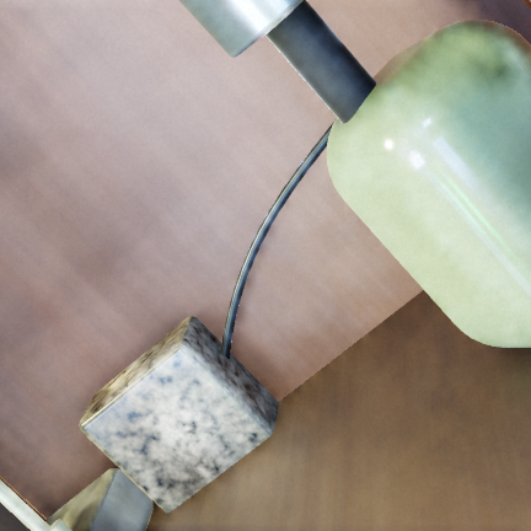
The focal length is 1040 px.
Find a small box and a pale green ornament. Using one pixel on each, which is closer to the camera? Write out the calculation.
Small box: pixel (178, 418), depth: about 46.2 cm
Pale green ornament: pixel (460, 176), depth: about 29.1 cm
Depths: 29.1 < 46.2
Closer: pale green ornament
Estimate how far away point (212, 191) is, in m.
0.456
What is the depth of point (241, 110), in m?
0.443
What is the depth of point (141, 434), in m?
0.466
